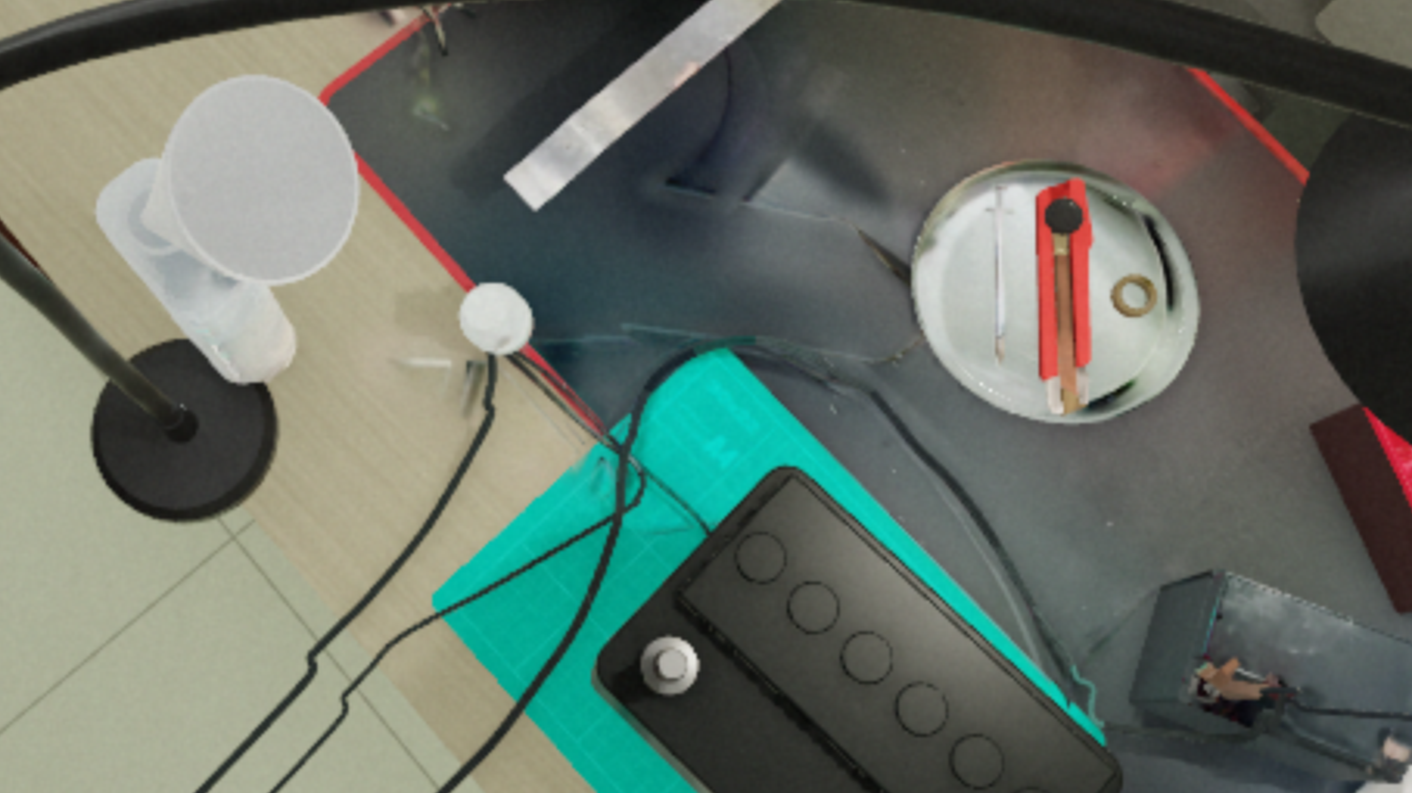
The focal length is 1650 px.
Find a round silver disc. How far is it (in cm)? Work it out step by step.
Pixel: (953, 309)
Opposite edges: (915, 290), (1196, 290)
Span in the image = 1196 − 915 = 281 px
Actual span ≈ 15.7 cm
Depth = focal length × actual span / span in the image = 1650 × 15.7 / 281 = 92.2 cm
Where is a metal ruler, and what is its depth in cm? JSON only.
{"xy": [576, 132], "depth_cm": 90.7}
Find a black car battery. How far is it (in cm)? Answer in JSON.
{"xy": [791, 667], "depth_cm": 69.5}
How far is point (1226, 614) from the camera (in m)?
0.807
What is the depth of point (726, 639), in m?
0.699
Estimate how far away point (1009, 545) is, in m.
0.904
